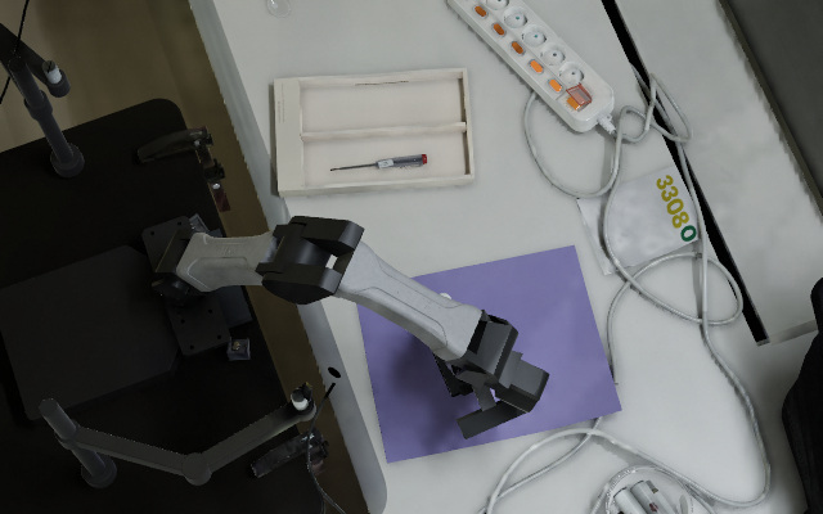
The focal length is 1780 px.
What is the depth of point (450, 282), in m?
2.523
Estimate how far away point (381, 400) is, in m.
2.463
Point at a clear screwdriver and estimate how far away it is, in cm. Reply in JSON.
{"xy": [405, 162], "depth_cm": 257.7}
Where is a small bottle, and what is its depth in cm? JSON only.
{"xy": [644, 499], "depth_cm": 235.4}
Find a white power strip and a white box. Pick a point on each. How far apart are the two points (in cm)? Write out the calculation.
White power strip: at (539, 54), depth ≈ 260.1 cm
White box: at (396, 107), depth ≈ 262.6 cm
Difference in the image plane ≈ 22.1 cm
Depth difference = 262.6 - 260.1 = 2.5 cm
Straight-line distance = √(difference in the image plane² + depth difference²) = √(22.1² + 2.5²) = 22.2 cm
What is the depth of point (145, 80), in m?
3.471
